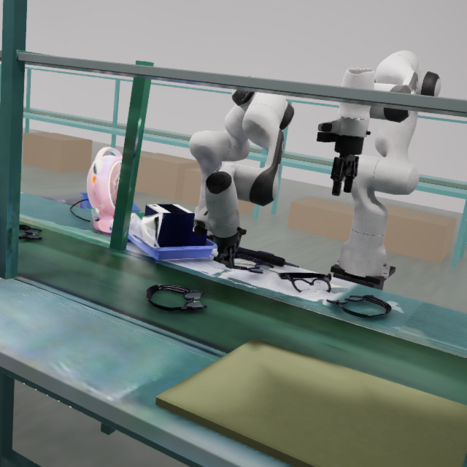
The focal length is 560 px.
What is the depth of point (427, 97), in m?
0.879
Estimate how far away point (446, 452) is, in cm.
89.5
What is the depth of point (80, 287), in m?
1.476
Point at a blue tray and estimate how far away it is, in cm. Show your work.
Pixel: (155, 251)
Endpoints: (139, 246), (212, 251)
Apparent size = √((212 - 139)² + (251 - 246)²) = 73 px
Actual size ≈ 24.2 cm
Distance from the camera = focal length · actual size / apparent size = 560 · 24.2 / 73 = 185.6 cm
